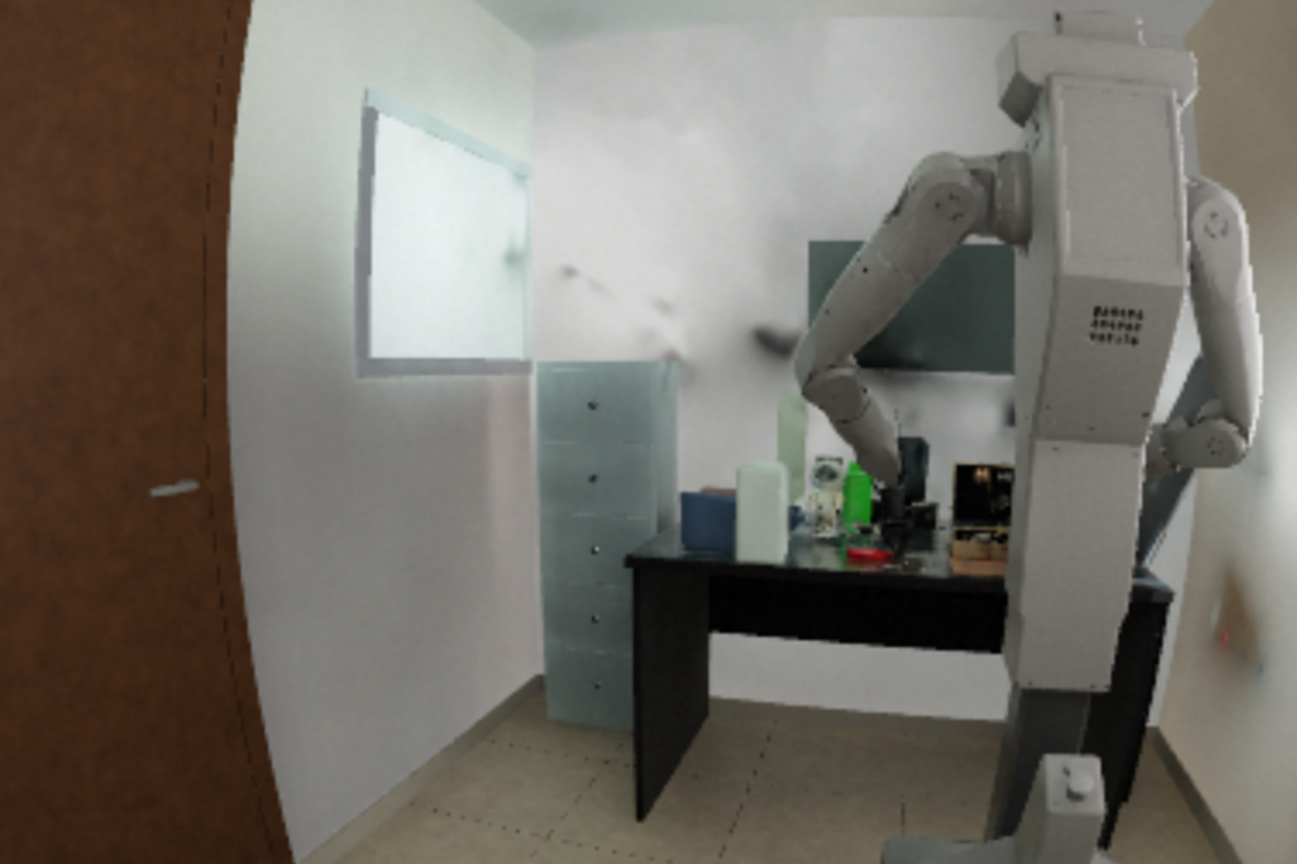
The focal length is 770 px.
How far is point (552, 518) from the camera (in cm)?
245.5
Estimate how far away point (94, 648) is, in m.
1.047
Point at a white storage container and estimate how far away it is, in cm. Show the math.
Pixel: (751, 476)
Edge pixels: (763, 461), (763, 563)
Apparent size = 563 - 461 = 102 px
Physical size ~ 23.0 cm
Depth = focal length * physical size / apparent size = 770 * 23.0 / 102 = 173.6 cm
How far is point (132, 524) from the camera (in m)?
1.129
